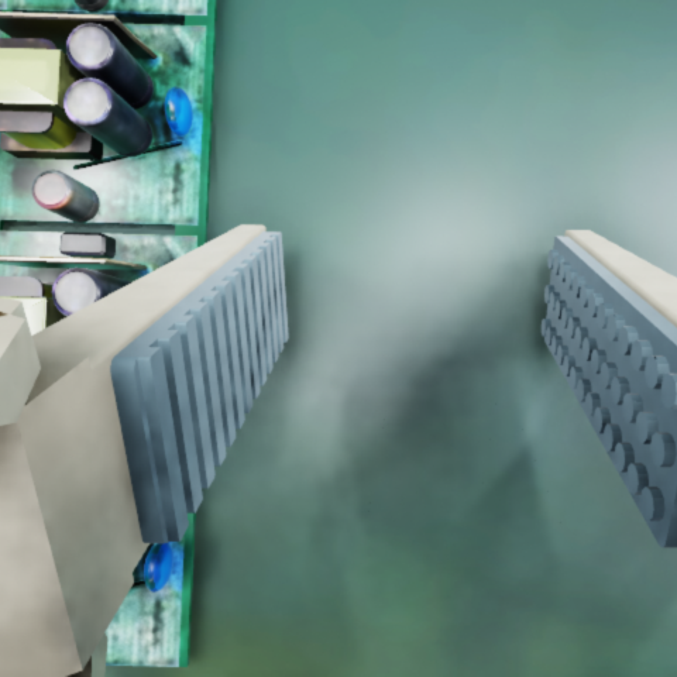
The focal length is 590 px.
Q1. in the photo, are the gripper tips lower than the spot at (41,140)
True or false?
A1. true

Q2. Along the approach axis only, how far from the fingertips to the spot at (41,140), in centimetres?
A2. 0.5 centimetres

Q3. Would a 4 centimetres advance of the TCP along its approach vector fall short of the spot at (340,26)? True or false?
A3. false

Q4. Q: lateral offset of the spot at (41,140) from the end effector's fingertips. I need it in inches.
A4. 2.5 inches left

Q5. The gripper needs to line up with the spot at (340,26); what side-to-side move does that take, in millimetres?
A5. 14 millimetres left

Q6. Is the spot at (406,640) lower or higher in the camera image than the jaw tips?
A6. lower

